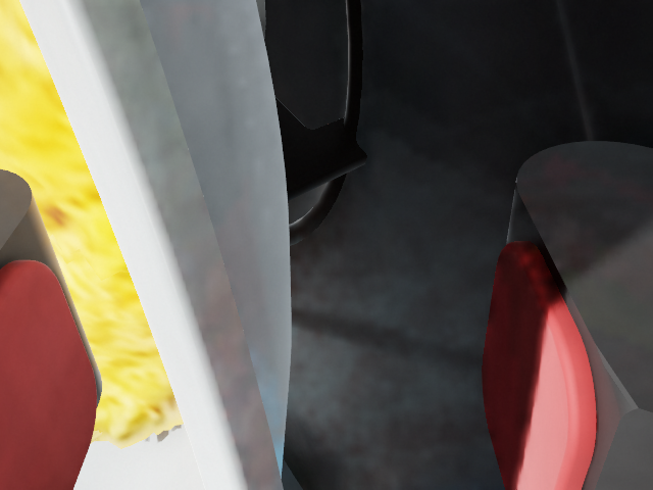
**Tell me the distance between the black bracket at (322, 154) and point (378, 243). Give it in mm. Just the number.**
33

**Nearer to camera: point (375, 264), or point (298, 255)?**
point (375, 264)

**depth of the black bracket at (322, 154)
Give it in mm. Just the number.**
175

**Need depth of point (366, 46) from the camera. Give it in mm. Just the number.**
160

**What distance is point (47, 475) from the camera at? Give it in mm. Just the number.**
85

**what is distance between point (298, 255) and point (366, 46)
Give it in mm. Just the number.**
92

